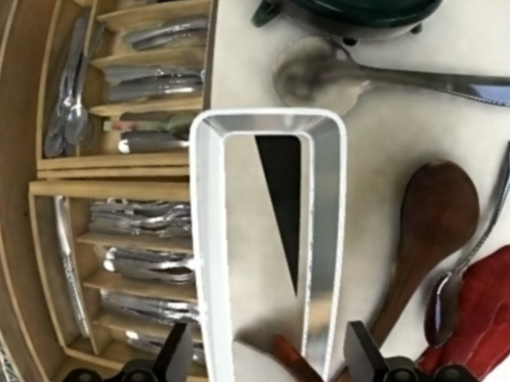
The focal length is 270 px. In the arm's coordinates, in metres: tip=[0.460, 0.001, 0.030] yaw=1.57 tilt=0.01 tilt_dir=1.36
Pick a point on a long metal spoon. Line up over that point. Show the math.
Long metal spoon: pixel (335, 70)
Going straight down, the gripper lands at: (267, 294)
Error right in the picture ~ 0.039 m
Error up in the picture ~ 0.135 m
Picture right, in the arm's axes = (cos(yaw), sin(yaw)) = (cos(1.57), sin(1.57)) = (0.001, 1.000)
Picture up, in the arm's axes = (-sin(yaw), cos(yaw)) = (-1.000, 0.001)
Move = error right * picture right + error up * picture up = 0.039 * (0.001, 1.000) + 0.135 * (-1.000, 0.001) = (-0.135, 0.039) m
New position = tip + move = (0.460, 0.001) + (-0.135, 0.039) = (0.325, 0.040) m
Distance to move = sqrt((-0.135)**2 + 0.039**2) = 0.141 m
Lined up already (within 0.02 m)? 0.141 >= 0.02, so no
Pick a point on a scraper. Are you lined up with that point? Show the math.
Scraper: pixel (250, 366)
Going straight down, the gripper lands at: (267, 294)
Error right in the picture ~ -0.011 m
Error up in the picture ~ -0.047 m
Picture right, in the arm's axes = (cos(yaw), sin(yaw)) = (cos(1.57), sin(1.57)) = (0.001, 1.000)
Picture up, in the arm's axes = (-sin(yaw), cos(yaw)) = (-1.000, 0.001)
Move = error right * picture right + error up * picture up = -0.011 * (0.001, 1.000) + (-0.047) * (-1.000, 0.001) = (0.047, -0.011) m
New position = tip + move = (0.460, 0.001) + (0.047, -0.011) = (0.507, -0.010) m
Distance to move = sqrt(0.047**2 + (-0.011)**2) = 0.048 m
Lined up (within 0.02 m)? 0.048 >= 0.02, so no
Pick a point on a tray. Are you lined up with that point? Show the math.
Tray: pixel (321, 253)
Going straight down, the gripper lands at: (267, 294)
Error right in the picture ~ 0.026 m
Error up in the picture ~ 0.037 m
Picture right, in the arm's axes = (cos(yaw), sin(yaw)) = (cos(1.57), sin(1.57)) = (0.001, 1.000)
Picture up, in the arm's axes = (-sin(yaw), cos(yaw)) = (-1.000, 0.001)
Move = error right * picture right + error up * picture up = 0.026 * (0.001, 1.000) + 0.037 * (-1.000, 0.001) = (-0.037, 0.026) m
New position = tip + move = (0.460, 0.001) + (-0.037, 0.026) = (0.423, 0.027) m
Distance to move = sqrt((-0.037)**2 + 0.026**2) = 0.045 m
Lined up (within 0.02 m)? 0.045 >= 0.02, so no
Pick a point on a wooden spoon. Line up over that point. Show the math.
Wooden spoon: pixel (448, 192)
Going straight down, the gripper lands at: (267, 294)
Error right in the picture ~ 0.116 m
Error up in the picture ~ 0.064 m
Picture right, in the arm's axes = (cos(yaw), sin(yaw)) = (cos(1.57), sin(1.57)) = (0.001, 1.000)
Picture up, in the arm's axes = (-sin(yaw), cos(yaw)) = (-1.000, 0.001)
Move = error right * picture right + error up * picture up = 0.116 * (0.001, 1.000) + 0.064 * (-1.000, 0.001) = (-0.064, 0.116) m
New position = tip + move = (0.460, 0.001) + (-0.064, 0.116) = (0.396, 0.117) m
Distance to move = sqrt((-0.064)**2 + 0.116**2) = 0.132 m
Lined up already (within 0.02 m)? 0.132 >= 0.02, so no
